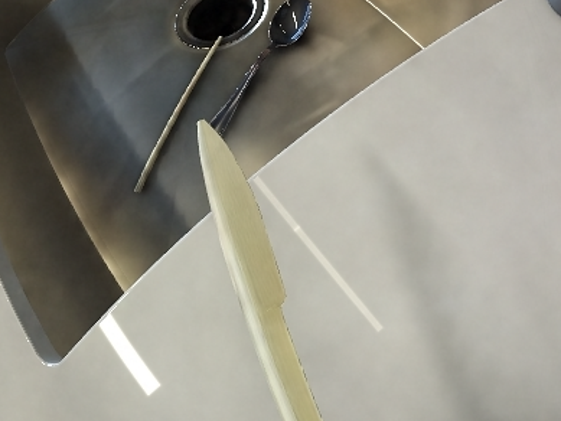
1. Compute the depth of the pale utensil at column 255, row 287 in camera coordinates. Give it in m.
0.112 m
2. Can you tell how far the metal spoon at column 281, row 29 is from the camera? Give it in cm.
41.3 cm
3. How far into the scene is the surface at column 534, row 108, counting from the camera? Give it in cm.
18.5 cm
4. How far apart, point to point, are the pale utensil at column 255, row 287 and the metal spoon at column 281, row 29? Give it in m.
0.379 m
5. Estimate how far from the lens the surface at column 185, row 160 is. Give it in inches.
15.9 in
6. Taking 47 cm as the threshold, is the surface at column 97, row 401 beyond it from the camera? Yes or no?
no
